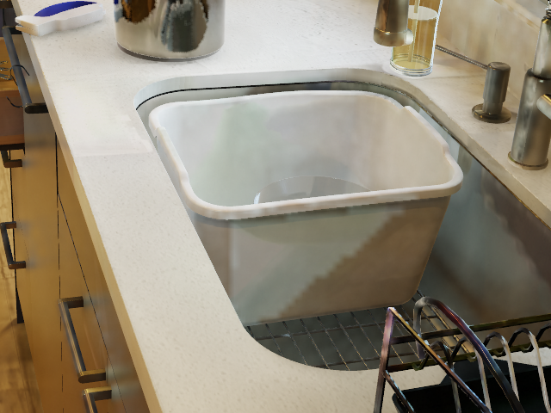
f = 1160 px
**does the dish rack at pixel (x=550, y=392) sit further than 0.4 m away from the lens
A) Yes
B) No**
A)

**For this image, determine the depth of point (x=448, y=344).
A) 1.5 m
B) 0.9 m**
A)

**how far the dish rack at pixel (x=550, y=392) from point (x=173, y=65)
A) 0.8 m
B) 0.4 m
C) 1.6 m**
A)

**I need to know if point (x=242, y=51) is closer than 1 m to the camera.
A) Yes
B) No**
B)

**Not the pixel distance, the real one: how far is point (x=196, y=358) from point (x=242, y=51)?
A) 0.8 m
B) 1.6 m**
A)

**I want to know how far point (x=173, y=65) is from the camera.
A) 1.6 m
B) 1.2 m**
A)

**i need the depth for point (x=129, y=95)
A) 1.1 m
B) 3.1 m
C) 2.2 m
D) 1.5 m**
D)

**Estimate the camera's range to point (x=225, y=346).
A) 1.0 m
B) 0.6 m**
A)

